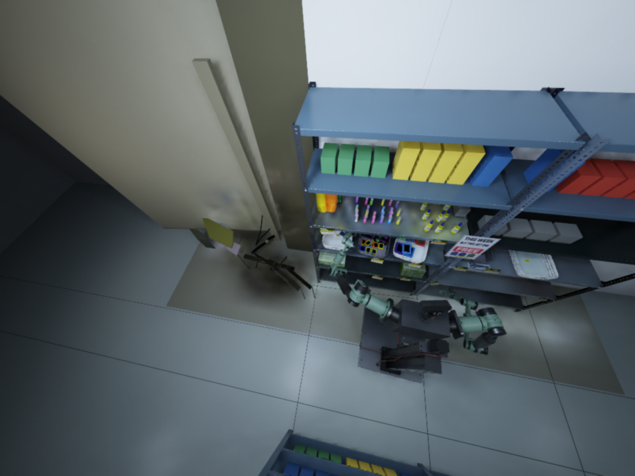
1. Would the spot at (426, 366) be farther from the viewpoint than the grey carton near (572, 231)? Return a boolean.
false
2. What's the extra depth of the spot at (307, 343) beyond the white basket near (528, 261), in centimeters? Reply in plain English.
Around 58 cm, I think.
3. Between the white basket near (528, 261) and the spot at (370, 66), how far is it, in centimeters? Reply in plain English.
Estimated: 194 cm.
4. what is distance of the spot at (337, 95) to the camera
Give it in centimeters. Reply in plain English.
Close to 106 cm.
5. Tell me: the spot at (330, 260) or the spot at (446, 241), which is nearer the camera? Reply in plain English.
The spot at (446, 241) is in front.
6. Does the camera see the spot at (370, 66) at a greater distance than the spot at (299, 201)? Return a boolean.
false
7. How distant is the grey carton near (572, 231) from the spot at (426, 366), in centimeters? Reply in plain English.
It comes to 129 cm.
